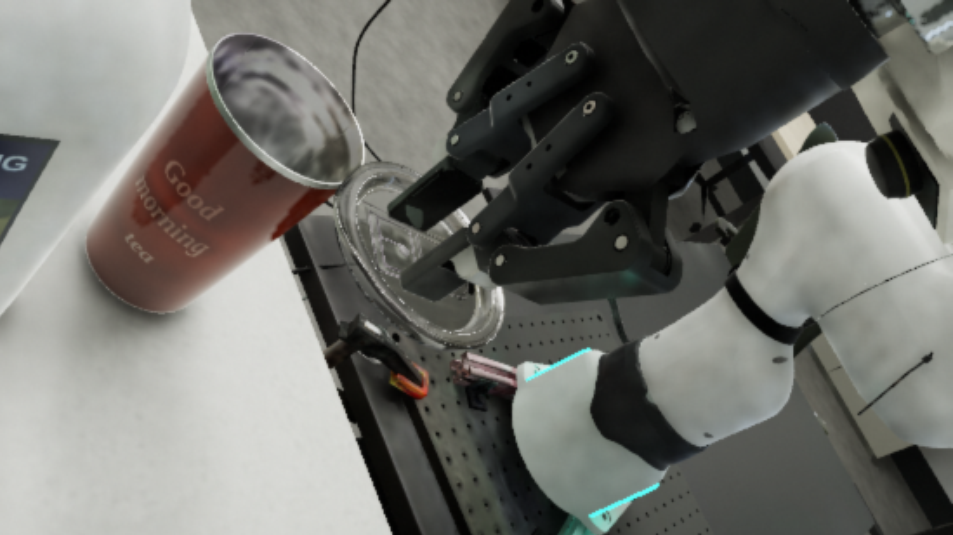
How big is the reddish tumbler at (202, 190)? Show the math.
Physical size ≈ 16.0 cm
Opposite edges: (106, 288), (320, 73)
Size in the image = √((320 − 106)² + (288 − 73)²) = 303 px
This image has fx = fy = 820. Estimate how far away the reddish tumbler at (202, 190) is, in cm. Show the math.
Depth = focal length × physical size / size in the image = 820 × 16.0 / 303 = 43.3 cm
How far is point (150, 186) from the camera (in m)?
0.40
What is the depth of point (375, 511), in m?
0.50
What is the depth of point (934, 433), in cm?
59.7
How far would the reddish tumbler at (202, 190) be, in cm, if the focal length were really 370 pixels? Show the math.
Depth = focal length × physical size / size in the image = 370 × 16.0 / 303 = 19.5 cm
